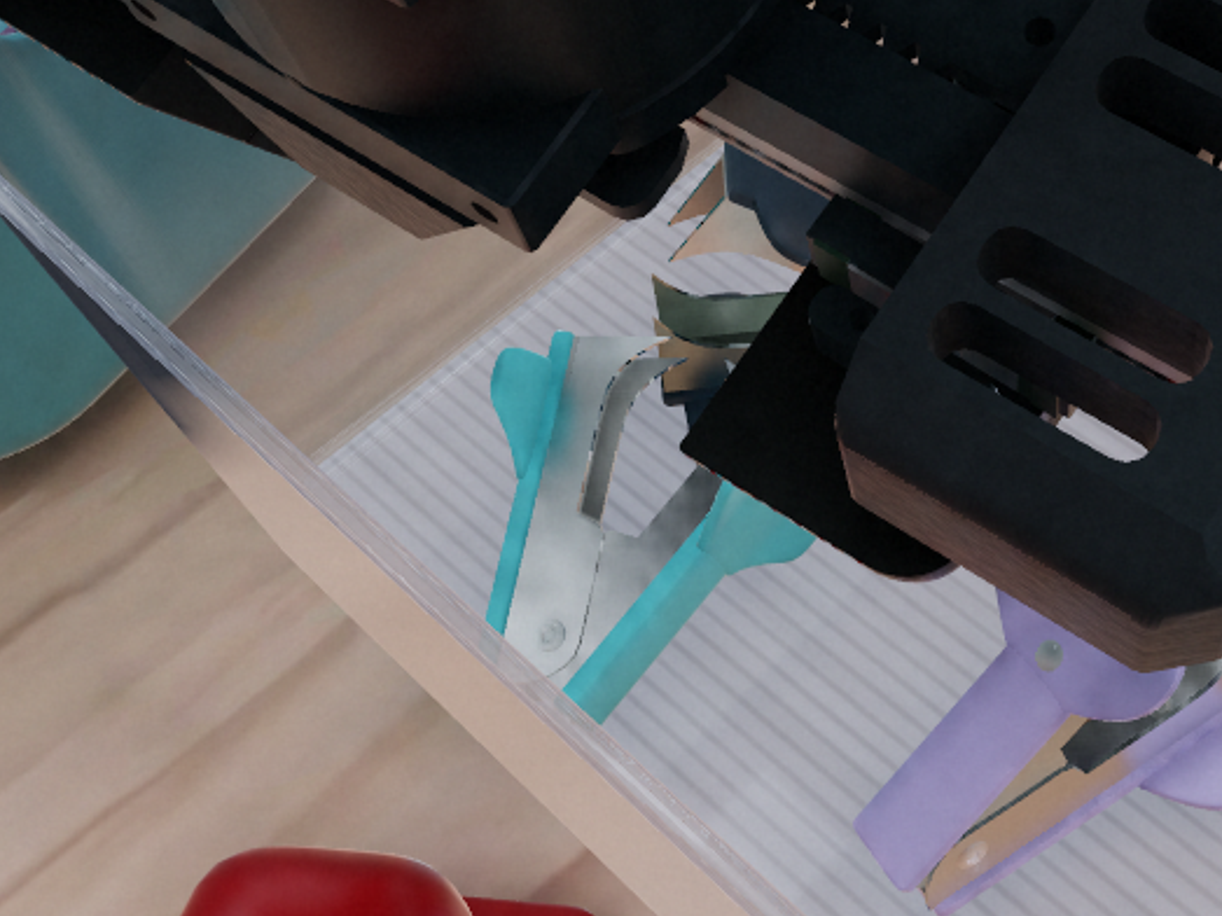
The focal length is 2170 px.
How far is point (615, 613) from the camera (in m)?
0.301
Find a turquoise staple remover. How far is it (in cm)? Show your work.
Position in the image: (620, 587)
Opposite edges: (490, 375), (692, 614)
Span in pixels = sqrt((692 - 490)^2 + (614 - 375)^2) = 313 px
Physical span: about 4.4 cm
Distance = focal length * physical span / span in pixels = 2170 * 4.4 / 313 = 30.5 cm
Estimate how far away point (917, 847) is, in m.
0.265
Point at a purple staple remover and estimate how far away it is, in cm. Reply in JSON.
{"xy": [991, 795], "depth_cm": 26.2}
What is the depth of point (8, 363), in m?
0.334
